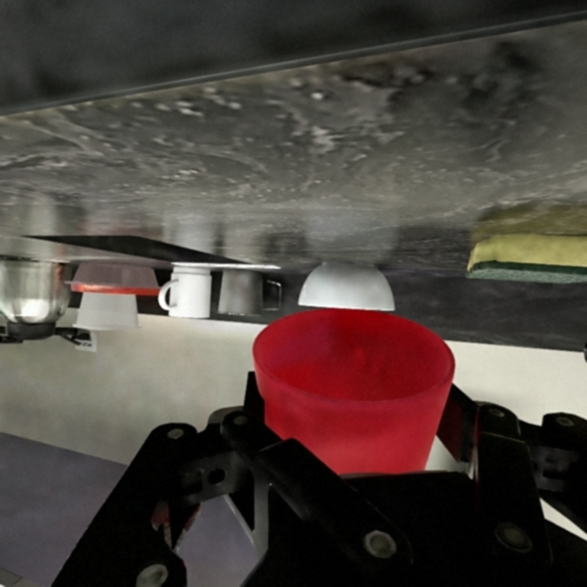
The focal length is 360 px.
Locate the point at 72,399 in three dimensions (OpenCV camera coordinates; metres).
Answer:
(-0.553, 0.266, 0.908)

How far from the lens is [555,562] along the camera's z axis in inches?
2.71

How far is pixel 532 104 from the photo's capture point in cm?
7.8

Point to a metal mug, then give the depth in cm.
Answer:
[236, 296], 63.4 cm

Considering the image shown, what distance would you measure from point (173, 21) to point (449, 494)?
0.406 feet

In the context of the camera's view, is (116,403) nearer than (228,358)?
No

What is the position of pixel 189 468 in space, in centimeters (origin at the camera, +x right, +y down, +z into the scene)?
(-2.9, 5.0, 10.3)

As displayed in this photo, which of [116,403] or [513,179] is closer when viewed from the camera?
[513,179]

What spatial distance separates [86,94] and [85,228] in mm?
227

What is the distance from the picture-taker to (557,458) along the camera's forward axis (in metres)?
0.11

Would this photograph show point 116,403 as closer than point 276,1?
No

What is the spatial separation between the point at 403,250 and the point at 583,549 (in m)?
0.25

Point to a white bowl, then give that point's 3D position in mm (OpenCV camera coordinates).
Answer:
(328, 293), at (38, 0, 398)

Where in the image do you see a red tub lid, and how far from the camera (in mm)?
(112,289), 659 mm

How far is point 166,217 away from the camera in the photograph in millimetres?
223

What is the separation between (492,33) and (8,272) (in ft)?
2.81

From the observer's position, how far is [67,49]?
0.09m

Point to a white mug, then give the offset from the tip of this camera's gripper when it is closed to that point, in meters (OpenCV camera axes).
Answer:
[198,294], offset (-0.199, -0.039, 0.505)

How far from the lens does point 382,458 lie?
0.379 ft

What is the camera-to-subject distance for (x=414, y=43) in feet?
0.20

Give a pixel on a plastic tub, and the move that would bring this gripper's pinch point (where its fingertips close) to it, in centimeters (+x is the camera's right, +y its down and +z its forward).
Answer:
[133, 277], offset (-32.8, -7.2, 52.4)

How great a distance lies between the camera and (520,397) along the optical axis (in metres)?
0.59
